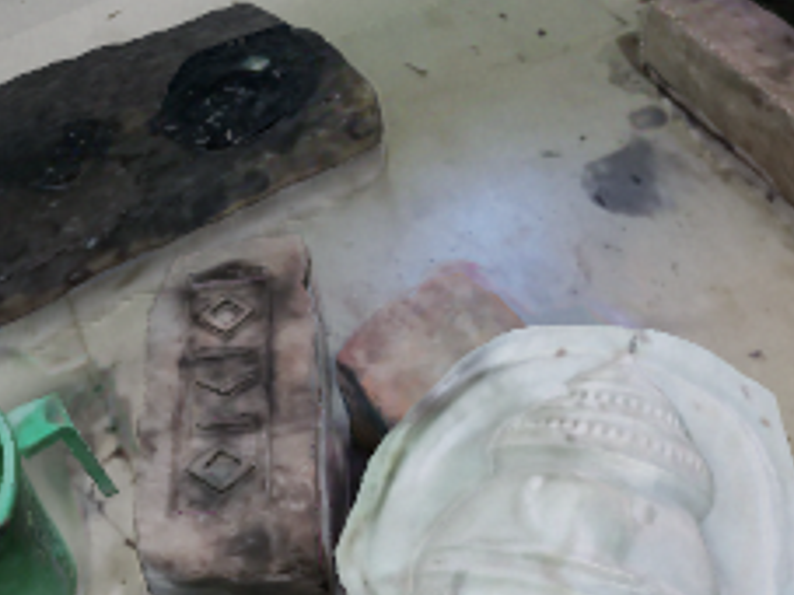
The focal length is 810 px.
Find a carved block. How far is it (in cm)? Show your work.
Position in the image: (229, 348)
Edge pixels: (136, 434), (324, 428)
Span in the image = √((324 - 136)² + (434 - 428)²) = 188 px
True span ≈ 11.0 cm
Depth = focal length · true span / span in the image = 810 · 11.0 / 188 = 47.4 cm
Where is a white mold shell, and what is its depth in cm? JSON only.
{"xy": [547, 477], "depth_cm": 35.4}
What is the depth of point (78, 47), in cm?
94.3
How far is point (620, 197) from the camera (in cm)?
64.5
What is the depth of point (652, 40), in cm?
73.5
